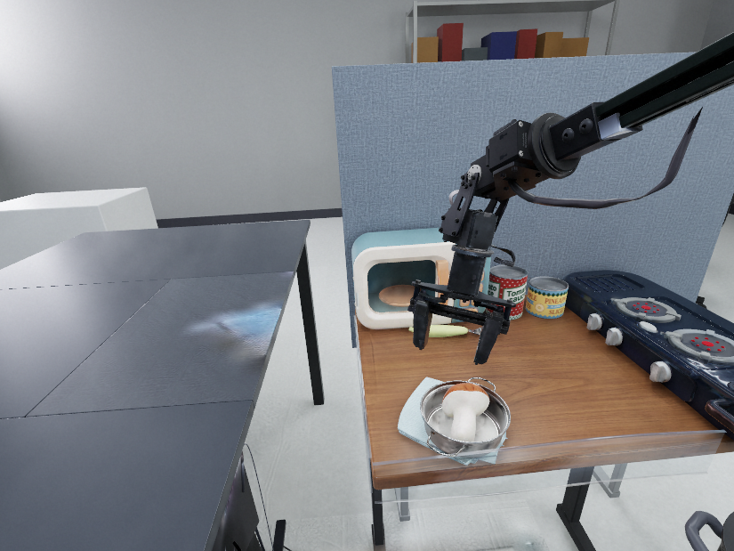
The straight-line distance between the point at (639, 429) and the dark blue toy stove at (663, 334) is 18 cm.
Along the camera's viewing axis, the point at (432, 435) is 42 cm out.
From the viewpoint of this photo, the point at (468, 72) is 64 cm away.
